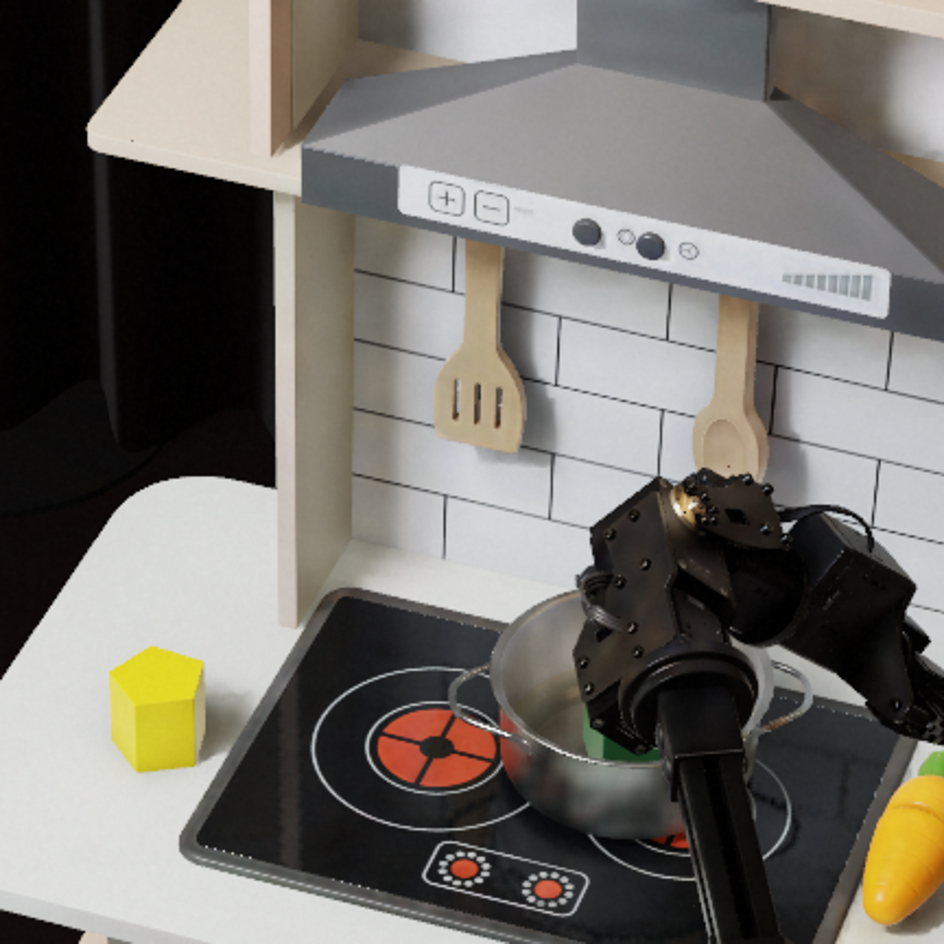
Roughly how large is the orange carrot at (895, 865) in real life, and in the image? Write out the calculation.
Real size ≈ 4.8 cm
Opposite edges: (863, 899), (941, 820)
Size in the image = sqrt((941 - 863)^2 + (899 - 820)^2) = 111 px
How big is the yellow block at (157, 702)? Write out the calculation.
Real size ≈ 5.3 cm
Opposite edges: (157, 646), (157, 771)
Size in the image = 771 - 646 = 125 px
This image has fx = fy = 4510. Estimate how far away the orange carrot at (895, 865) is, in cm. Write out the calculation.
Depth = focal length * real size / size in the image = 4510 * 4.8 / 111 = 195.0 cm
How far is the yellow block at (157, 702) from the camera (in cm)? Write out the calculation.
Depth = focal length * real size / size in the image = 4510 * 5.3 / 125 = 191.2 cm
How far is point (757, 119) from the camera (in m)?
1.778
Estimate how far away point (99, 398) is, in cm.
303.5
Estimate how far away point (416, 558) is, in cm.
205.1
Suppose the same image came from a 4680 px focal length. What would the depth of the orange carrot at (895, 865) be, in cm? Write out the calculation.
Depth = focal length * real size / size in the image = 4680 * 4.8 / 111 = 202.4 cm
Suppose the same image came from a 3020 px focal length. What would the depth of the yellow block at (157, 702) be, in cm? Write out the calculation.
Depth = focal length * real size / size in the image = 3020 * 5.3 / 125 = 128.0 cm
